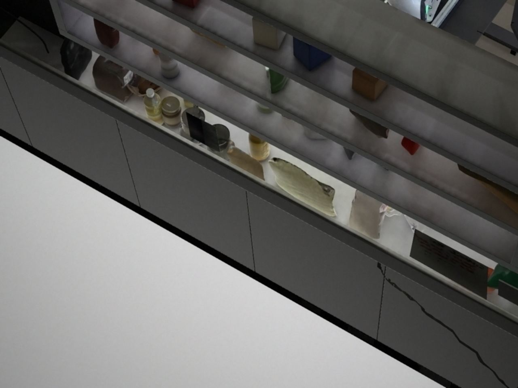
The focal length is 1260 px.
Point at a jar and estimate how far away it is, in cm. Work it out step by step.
Position in the image: (169, 104)
Endpoints: (161, 113), (181, 110)
Size in pixels = sqrt((181 - 161)**2 + (113 - 110)**2) = 20 px
Real size ~ 7.5 cm
Distance from the camera = focal length * real size / size in pixels = 1260 * 7.5 / 20 = 472.5 cm
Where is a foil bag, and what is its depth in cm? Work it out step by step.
Position in the image: (311, 197)
Endpoints: (270, 166), (332, 203)
Size in pixels = sqrt((332 - 270)**2 + (203 - 166)**2) = 72 px
Real size ~ 26.4 cm
Distance from the camera = focal length * real size / size in pixels = 1260 * 26.4 / 72 = 462.0 cm
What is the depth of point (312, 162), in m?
4.184
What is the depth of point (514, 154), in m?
3.612
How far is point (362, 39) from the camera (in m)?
3.531
